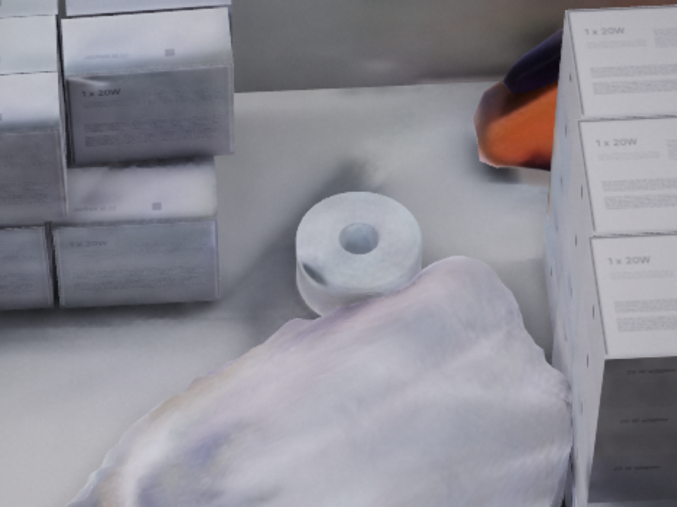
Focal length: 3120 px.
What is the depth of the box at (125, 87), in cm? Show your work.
Physical span ≈ 9.8 cm
Endpoints: (65, 92), (233, 80)
Span in pixels = √((233 − 65)² + (92 − 80)²) = 168 px
Distance from the camera = focal length × physical span ÷ span in pixels = 3120 × 9.8 ÷ 168 = 182.0 cm
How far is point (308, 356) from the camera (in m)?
1.819
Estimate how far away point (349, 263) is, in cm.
186.7
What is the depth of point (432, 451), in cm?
175.4
